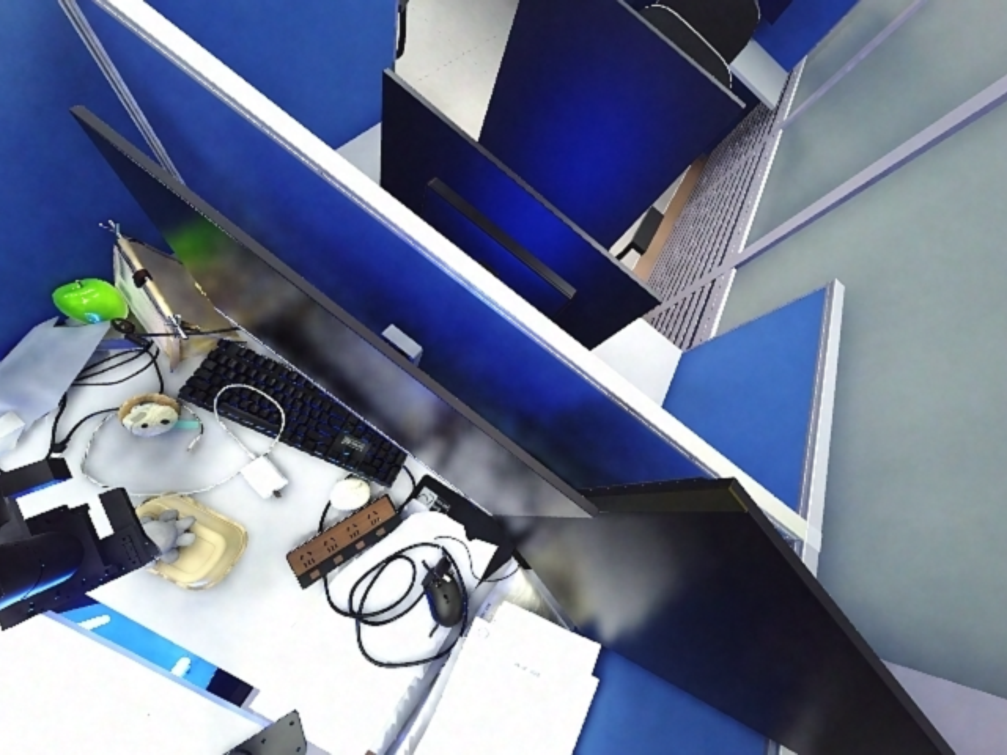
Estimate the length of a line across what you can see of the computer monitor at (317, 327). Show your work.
Physical size ≈ 61.8 cm
Edges: (113, 171), (564, 517)
Size in pixels = sqrt((564 - 113)^2 + (517 - 171)^2) = 568 px
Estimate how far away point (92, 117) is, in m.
0.311
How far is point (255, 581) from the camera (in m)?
0.627
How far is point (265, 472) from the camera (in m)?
0.654
